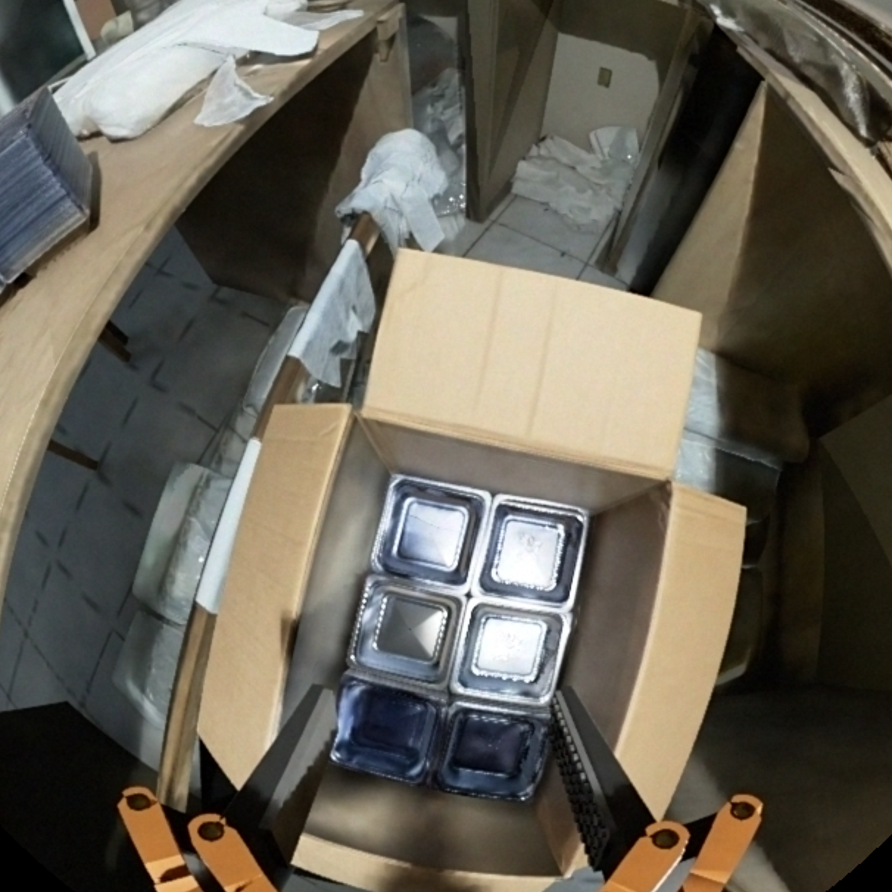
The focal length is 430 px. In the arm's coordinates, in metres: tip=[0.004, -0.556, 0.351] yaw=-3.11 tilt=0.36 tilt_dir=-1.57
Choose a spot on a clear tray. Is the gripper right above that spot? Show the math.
Clear tray: at (542, 567)
Where the gripper would land: (444, 615)
Error right in the image: about 0.102 m
Error up in the image: about 0.048 m
Image right, in the arm's axes = (cos(yaw), sin(yaw)) = (cos(-3.11), sin(-3.11)) = (-1.000, -0.032)
Image up, in the arm's axes = (-sin(yaw), cos(yaw)) = (0.032, -1.000)
Move = error right * image right + error up * image up = 0.102 * (-1.000, -0.032) + 0.048 * (0.032, -1.000) = (-0.100, -0.051) m
New position = tip + move = (0.004, -0.556) + (-0.100, -0.051) = (-0.096, -0.607) m
Length of the move = sqrt((-0.100)^2 + (-0.051)^2) = 0.112 m
Lined up (within 0.02 m)? 0.112 >= 0.02, so no
